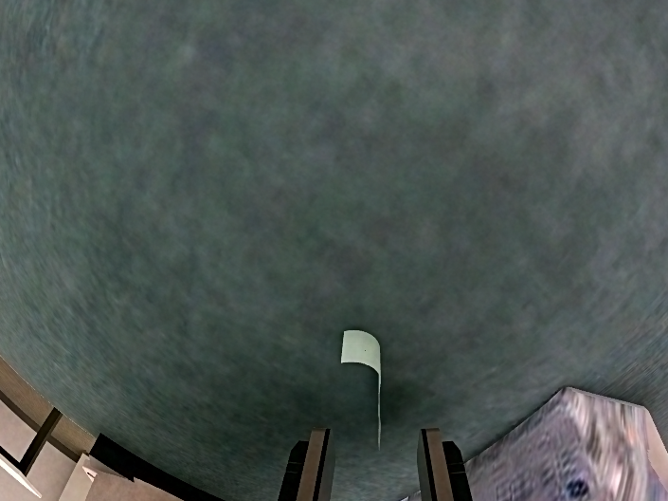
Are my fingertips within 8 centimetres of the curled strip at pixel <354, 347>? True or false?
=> true
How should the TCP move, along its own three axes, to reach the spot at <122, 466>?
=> left: 22.3 centimetres, down: 12.4 centimetres, forward: 4.0 centimetres
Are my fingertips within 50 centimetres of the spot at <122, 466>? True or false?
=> true
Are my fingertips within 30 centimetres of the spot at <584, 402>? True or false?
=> true
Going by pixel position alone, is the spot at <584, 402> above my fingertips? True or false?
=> true
